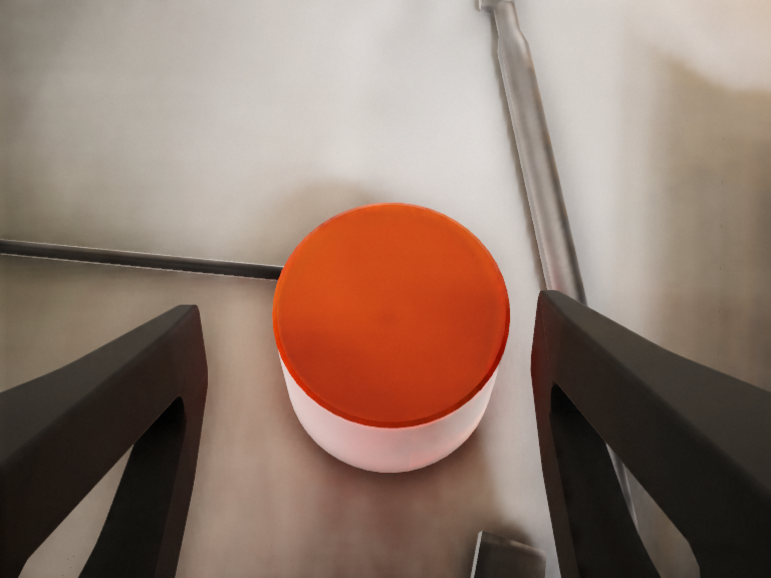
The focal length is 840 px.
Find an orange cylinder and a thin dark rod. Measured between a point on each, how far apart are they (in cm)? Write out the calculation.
Orange cylinder: at (373, 368), depth ≈ 11.3 cm
Thin dark rod: at (170, 263), depth ≈ 15.1 cm
Difference in the image plane ≈ 4.0 cm
Depth difference = 15.1 - 11.3 = 3.8 cm
Distance = sqrt(difference in the image plane^2 + depth difference^2) = sqrt(4.0^2 + 3.8^2) = 5.5 cm
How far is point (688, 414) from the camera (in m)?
0.069
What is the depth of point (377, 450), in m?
0.124
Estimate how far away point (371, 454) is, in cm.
12.8
